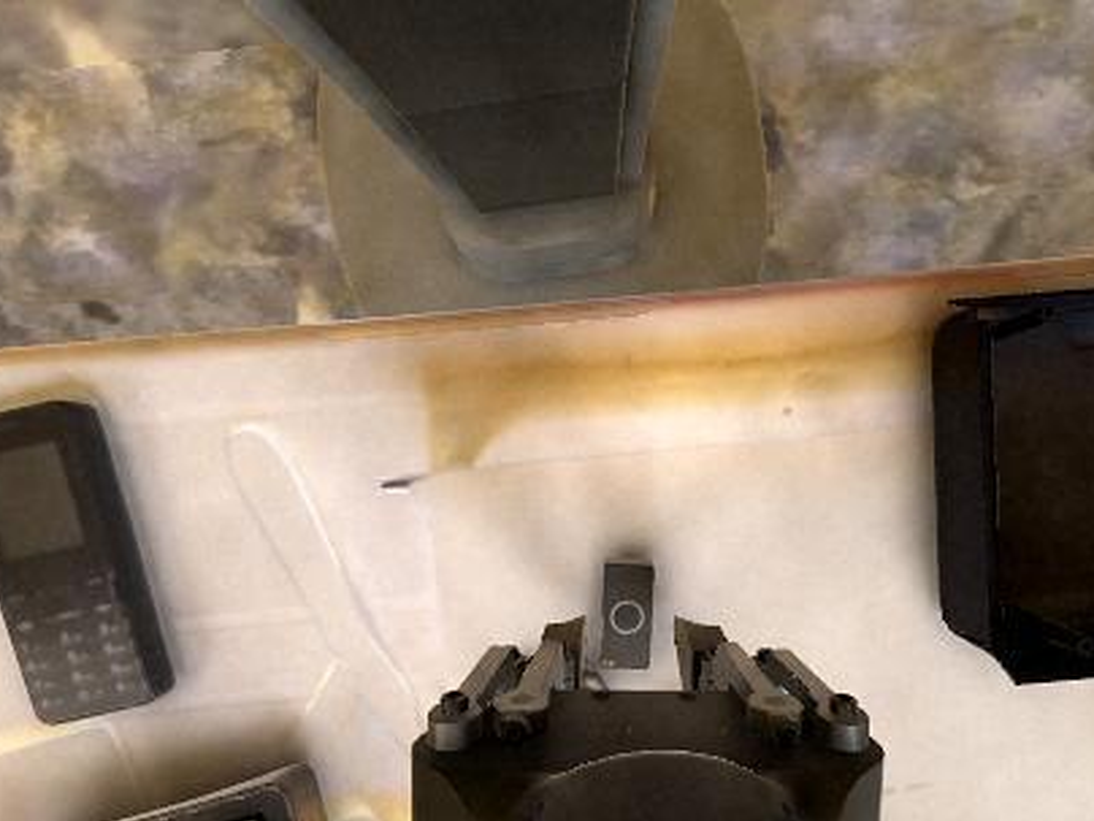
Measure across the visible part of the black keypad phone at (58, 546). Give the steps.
Physical span ≈ 11.9 cm
Edges: (17, 406), (108, 712)
Apparent span = √((108 − 17)² + (712 − 406)²) = 319 px
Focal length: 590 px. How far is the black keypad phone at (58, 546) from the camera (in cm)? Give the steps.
Depth = focal length × physical span / apparent span = 590 × 11.9 / 319 = 22.0 cm
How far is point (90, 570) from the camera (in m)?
0.220
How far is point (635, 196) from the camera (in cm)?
63.1
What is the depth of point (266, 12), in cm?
26.7
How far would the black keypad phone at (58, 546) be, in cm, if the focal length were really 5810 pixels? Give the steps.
Depth = focal length × physical span / apparent span = 5810 × 11.9 / 319 = 216.7 cm
